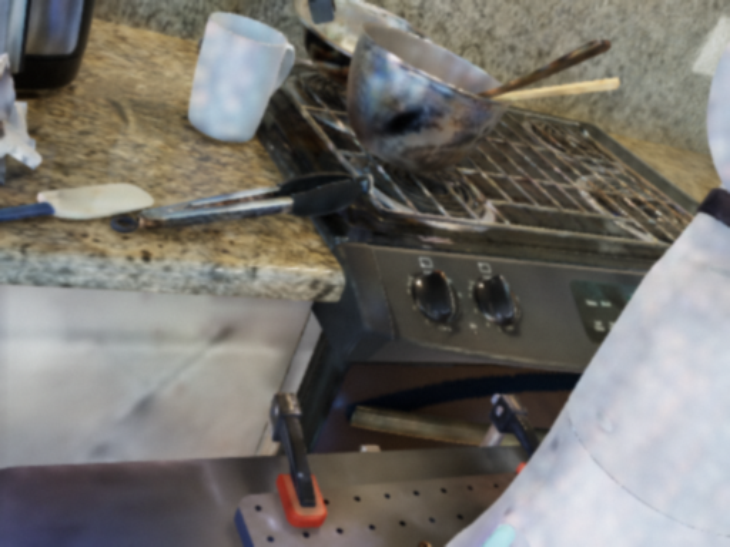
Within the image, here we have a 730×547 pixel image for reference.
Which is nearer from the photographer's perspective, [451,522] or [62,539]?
[62,539]

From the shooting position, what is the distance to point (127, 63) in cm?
105.7

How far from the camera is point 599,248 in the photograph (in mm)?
1044

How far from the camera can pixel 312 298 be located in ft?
2.57

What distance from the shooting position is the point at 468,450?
2.292 ft

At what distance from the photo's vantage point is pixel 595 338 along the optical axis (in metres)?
0.91

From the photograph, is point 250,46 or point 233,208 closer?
point 233,208

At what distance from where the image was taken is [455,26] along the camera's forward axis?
138.9 cm

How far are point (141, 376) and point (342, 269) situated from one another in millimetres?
220

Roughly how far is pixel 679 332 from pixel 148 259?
45.9 cm

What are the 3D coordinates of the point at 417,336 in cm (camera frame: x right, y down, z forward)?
(4.9, 6.0, 78.6)

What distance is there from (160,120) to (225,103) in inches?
3.23

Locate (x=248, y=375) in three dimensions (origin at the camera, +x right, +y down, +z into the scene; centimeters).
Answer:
(-12.0, 10.5, 85.6)

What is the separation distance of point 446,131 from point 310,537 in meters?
0.51

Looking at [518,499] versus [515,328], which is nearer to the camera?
[518,499]

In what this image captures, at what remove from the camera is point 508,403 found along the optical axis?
70.5 centimetres

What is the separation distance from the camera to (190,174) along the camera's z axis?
85.1 cm
